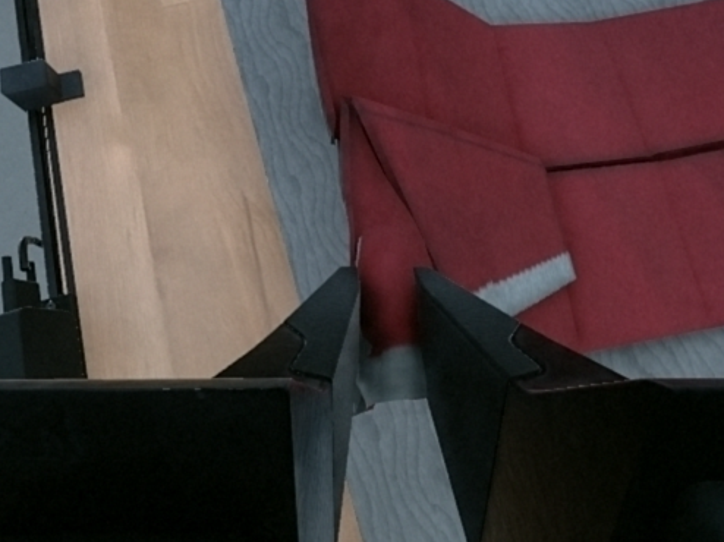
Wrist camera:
I'm trying to tell which is farther from the camera, point 707,337 or point 402,277.

point 707,337

How far off is point 271,242 from whoever took this picture?

12.3 inches

What distance is point 405,422 from the camera at?

8.8 inches

how far past point 394,40 is point 254,315, depth-wise

5.3 inches

Checking: how far is point 394,40 from point 126,270?

9.3 inches

What's the camera's distance to point 126,270?

12.0 inches

